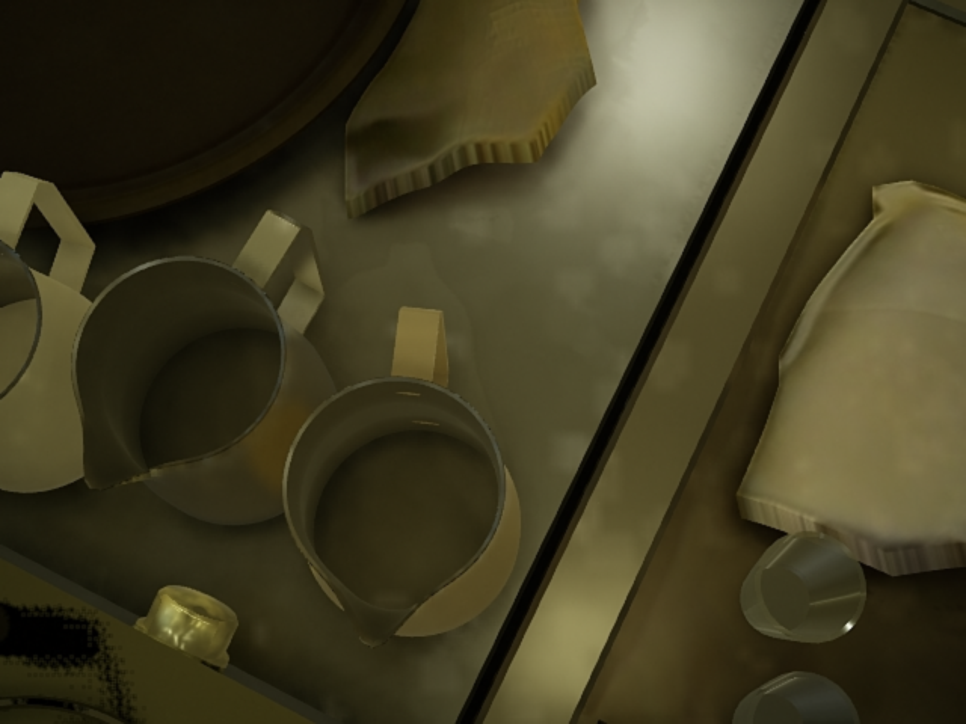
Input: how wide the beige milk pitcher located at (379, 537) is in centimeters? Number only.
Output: 7.4
